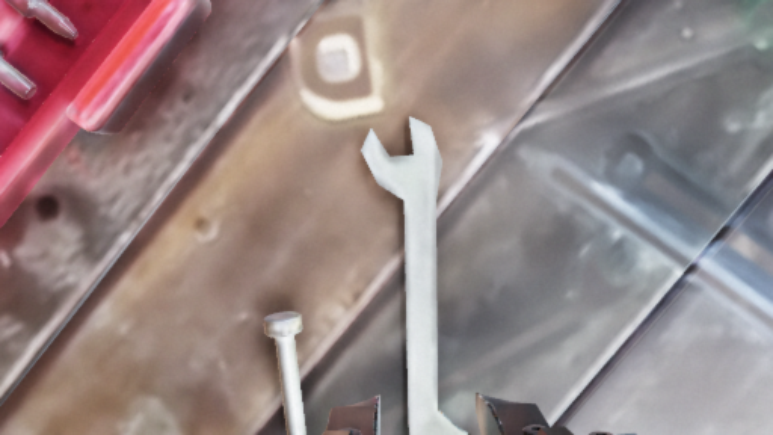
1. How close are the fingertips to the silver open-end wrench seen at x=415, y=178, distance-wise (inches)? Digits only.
3.0
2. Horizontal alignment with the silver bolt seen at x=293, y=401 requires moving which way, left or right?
left
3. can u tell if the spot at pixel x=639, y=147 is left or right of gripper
right
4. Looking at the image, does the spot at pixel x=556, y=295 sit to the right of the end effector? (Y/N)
Y
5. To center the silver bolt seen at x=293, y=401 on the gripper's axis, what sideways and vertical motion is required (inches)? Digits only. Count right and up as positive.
(-1.7, -0.4)
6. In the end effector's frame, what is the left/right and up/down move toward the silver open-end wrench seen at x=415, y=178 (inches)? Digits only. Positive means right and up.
(-0.1, +2.6)
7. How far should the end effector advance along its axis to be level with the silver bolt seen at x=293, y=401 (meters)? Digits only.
0.035
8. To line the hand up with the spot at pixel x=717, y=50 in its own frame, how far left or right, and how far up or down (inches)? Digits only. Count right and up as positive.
(+4.0, +4.3)
